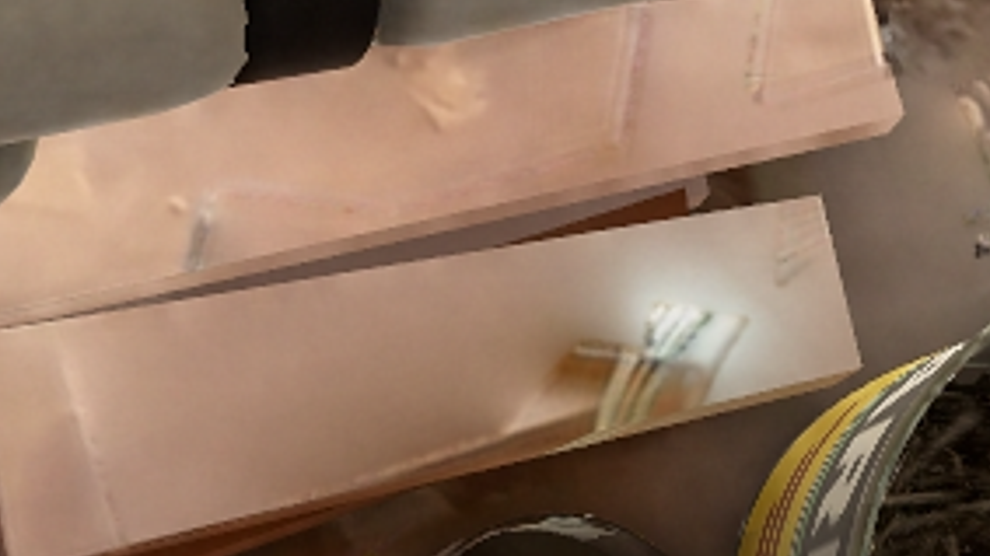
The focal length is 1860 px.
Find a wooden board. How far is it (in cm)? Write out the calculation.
Location: (96, 389)
Edges: (398, 264), (437, 481)
Apparent size = sqrt((437 - 398)**2 + (481 - 264)**2) = 220 px
Real size ~ 6.4 cm
Distance = focal length * real size / apparent size = 1860 * 6.4 / 220 = 54.1 cm
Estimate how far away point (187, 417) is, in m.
0.526
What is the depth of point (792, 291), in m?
0.543
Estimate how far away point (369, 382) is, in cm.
53.1
